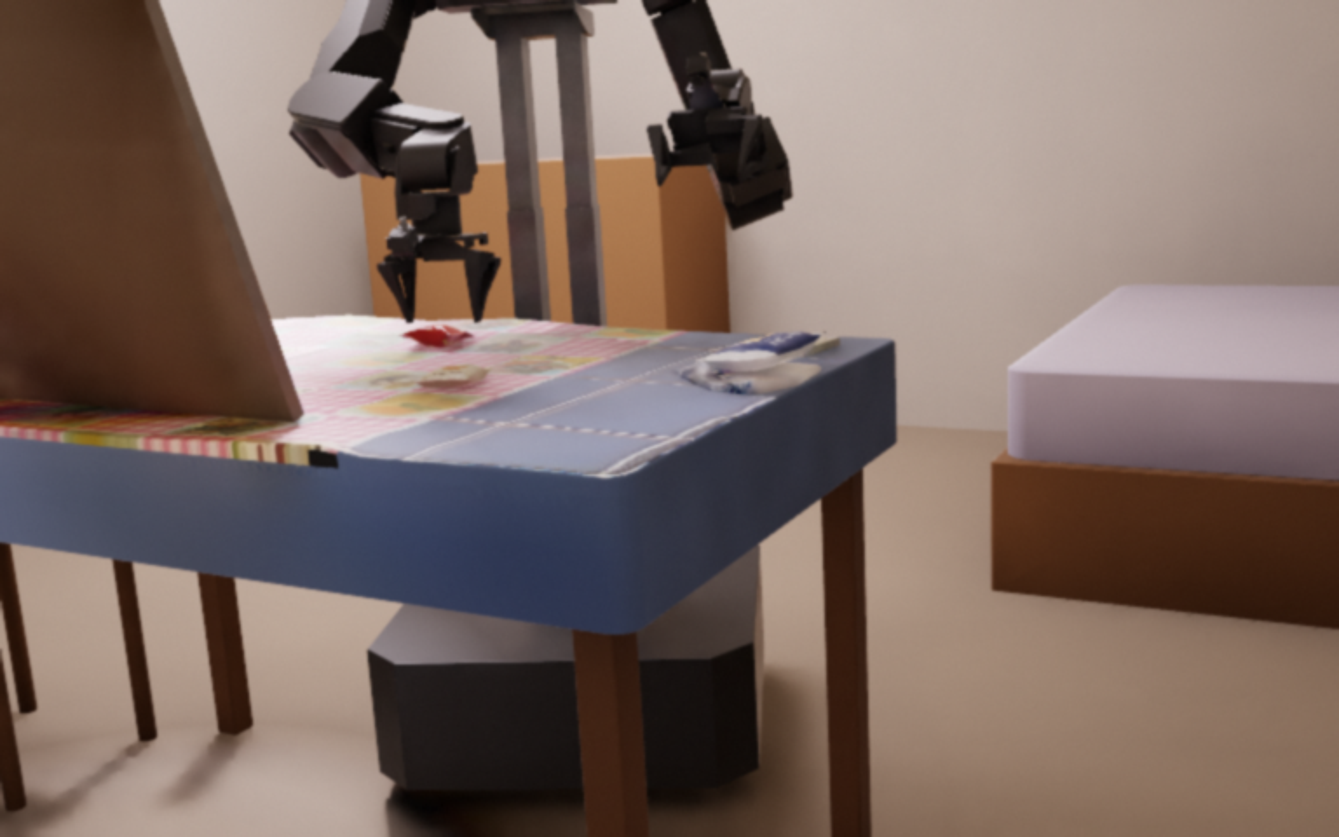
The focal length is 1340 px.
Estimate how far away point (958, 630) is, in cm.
272.0
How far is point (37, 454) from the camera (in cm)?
147.2
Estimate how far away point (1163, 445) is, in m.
2.716
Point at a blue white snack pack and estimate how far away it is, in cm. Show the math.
Position in the image: (795, 344)
Edge pixels: (712, 366), (819, 337)
Span in the image = sqrt((819 - 712)^2 + (366 - 337)^2) = 111 px
Real span: about 12.8 cm
Distance from the camera = focal length * real span / span in the image = 1340 * 12.8 / 111 = 154.5 cm
